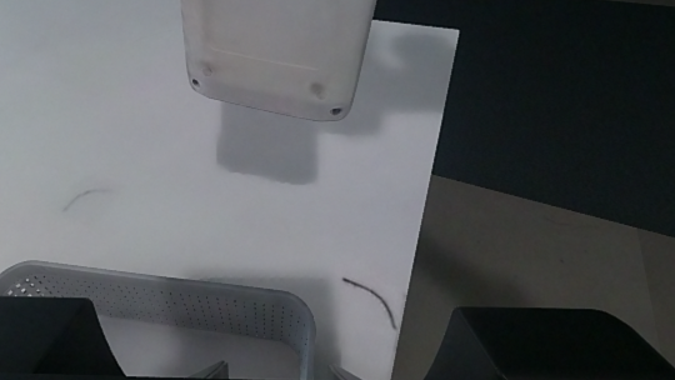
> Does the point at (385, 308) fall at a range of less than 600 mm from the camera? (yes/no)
yes
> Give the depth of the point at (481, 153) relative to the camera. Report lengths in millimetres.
approximately 1434 mm
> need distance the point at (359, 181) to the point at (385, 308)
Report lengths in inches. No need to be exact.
approximately 4 in
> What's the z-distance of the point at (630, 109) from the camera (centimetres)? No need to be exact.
approximately 161 cm
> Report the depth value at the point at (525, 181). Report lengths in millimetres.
approximately 1361 mm
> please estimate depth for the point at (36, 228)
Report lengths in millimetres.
approximately 293 mm
